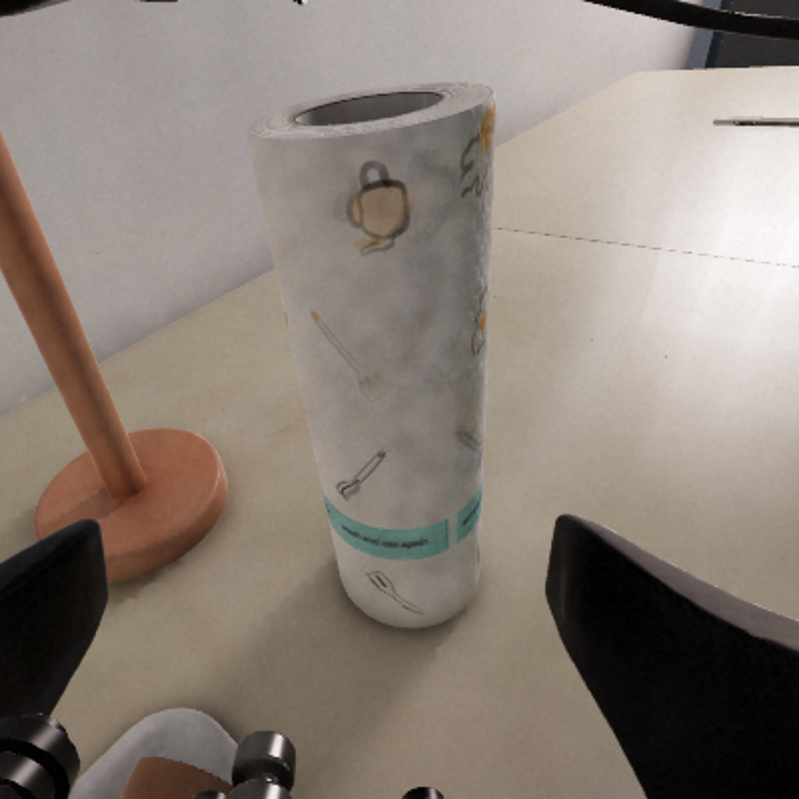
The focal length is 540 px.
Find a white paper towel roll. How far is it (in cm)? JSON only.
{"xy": [384, 420], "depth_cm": 20.5}
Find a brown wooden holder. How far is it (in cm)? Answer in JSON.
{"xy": [160, 484], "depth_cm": 37.2}
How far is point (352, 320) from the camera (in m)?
0.18
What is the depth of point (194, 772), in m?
0.20
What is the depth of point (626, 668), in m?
0.09
